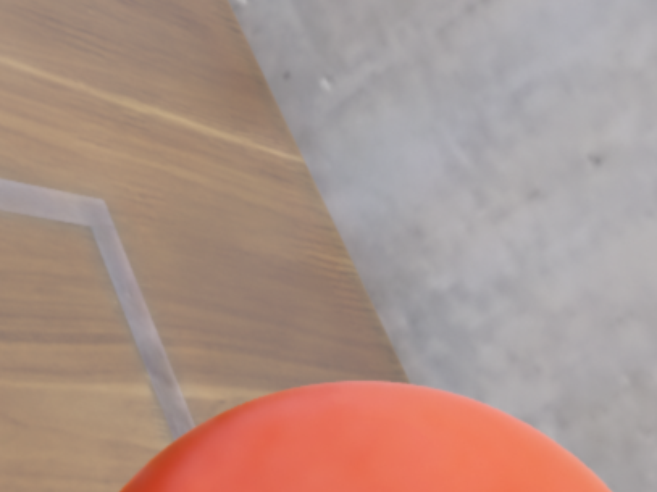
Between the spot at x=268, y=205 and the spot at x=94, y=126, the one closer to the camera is the spot at x=94, y=126.
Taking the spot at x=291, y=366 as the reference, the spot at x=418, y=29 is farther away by 12.7 cm.
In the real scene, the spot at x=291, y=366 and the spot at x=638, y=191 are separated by 20.6 cm, point to point.
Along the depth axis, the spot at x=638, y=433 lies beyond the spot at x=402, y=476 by 61.6 cm.
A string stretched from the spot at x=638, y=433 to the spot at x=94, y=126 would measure 31.5 cm.
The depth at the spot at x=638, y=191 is 73.5 cm.
